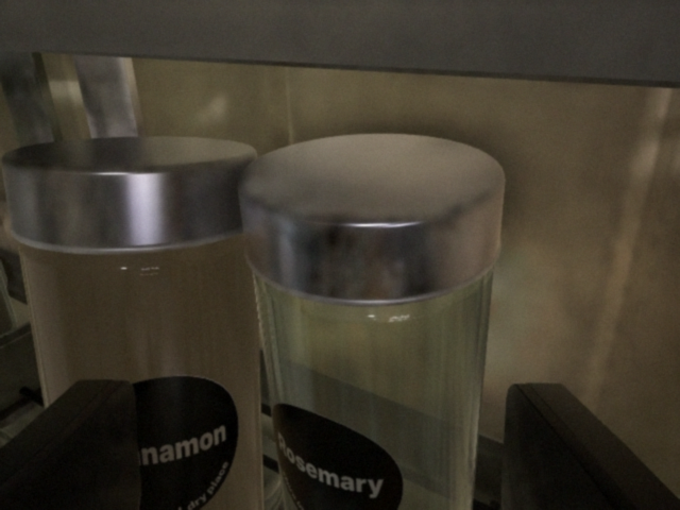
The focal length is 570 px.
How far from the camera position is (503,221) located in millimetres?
121

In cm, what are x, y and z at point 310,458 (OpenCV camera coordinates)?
(-0.5, 3.6, 10.2)

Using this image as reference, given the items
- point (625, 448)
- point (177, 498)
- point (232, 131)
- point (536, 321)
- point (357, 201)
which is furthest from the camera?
point (232, 131)

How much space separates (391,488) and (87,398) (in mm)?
54

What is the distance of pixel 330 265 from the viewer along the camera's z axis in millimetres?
80

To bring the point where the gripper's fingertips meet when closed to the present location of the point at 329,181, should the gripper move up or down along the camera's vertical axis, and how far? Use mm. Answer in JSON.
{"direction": "up", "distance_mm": 39}

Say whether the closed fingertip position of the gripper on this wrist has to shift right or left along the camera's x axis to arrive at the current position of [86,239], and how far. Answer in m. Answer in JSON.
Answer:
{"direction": "left", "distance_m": 0.036}

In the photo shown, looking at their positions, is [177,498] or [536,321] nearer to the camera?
[177,498]

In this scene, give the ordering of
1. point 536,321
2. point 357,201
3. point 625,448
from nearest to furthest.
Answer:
point 625,448
point 357,201
point 536,321

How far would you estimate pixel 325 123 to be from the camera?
136 millimetres

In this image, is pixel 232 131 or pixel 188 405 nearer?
pixel 188 405

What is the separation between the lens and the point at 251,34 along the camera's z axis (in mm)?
31

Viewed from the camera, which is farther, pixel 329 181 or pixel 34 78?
pixel 34 78

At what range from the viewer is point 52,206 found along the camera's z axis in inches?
3.43

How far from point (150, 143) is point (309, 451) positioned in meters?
0.07

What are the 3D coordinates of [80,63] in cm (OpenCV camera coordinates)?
(-8.0, -5.9, 17.4)

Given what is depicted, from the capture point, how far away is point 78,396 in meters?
0.07

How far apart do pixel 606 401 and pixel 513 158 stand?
0.191ft

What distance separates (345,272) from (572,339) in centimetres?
6.7

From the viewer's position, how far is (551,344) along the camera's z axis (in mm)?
126

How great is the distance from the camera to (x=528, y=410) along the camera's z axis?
0.07 metres

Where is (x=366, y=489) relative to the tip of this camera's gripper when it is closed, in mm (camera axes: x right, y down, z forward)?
(7, 14, 12)

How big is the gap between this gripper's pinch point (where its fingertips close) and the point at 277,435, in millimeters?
25

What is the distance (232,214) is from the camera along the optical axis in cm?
9.8

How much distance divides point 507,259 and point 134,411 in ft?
0.27

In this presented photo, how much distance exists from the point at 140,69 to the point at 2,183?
11.5 cm

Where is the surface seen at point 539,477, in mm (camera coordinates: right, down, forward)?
(24, 27, 69)
